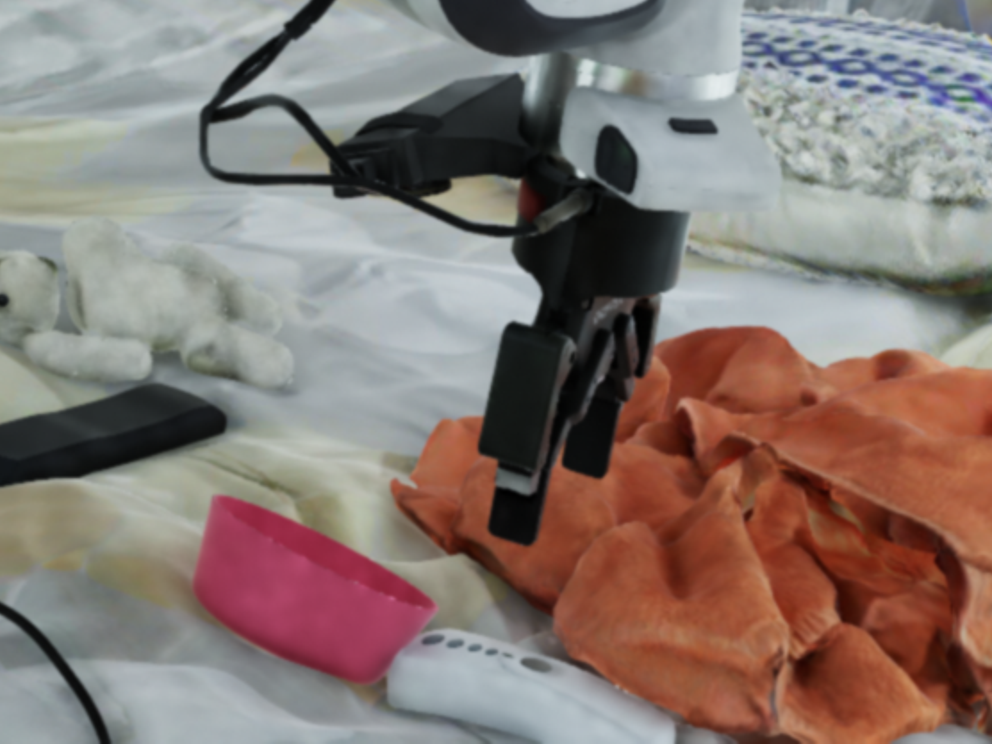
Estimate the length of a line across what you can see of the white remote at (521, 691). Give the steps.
Physical span ≈ 13.2 cm
Edge pixels: (392, 660), (674, 728)
Apparent span = √((674 - 392)² + (728 - 660)²) = 290 px
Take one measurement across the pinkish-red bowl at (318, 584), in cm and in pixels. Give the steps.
Physical span ≈ 10.5 cm
Edge pixels: (199, 545), (403, 647)
Apparent span = √((403 - 199)² + (647 - 545)²) = 228 px
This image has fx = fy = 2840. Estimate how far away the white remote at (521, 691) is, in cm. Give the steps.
Depth = focal length × physical span / apparent span = 2840 × 13.2 / 290 = 129.3 cm
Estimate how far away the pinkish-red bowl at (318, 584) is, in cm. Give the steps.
Depth = focal length × physical span / apparent span = 2840 × 10.5 / 228 = 130.8 cm
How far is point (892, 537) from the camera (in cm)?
136.4
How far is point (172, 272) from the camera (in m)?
1.72
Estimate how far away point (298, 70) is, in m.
2.37
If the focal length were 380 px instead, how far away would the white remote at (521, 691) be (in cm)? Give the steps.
Depth = focal length × physical span / apparent span = 380 × 13.2 / 290 = 17.3 cm
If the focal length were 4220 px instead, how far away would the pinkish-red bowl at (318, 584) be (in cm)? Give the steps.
Depth = focal length × physical span / apparent span = 4220 × 10.5 / 228 = 194.3 cm
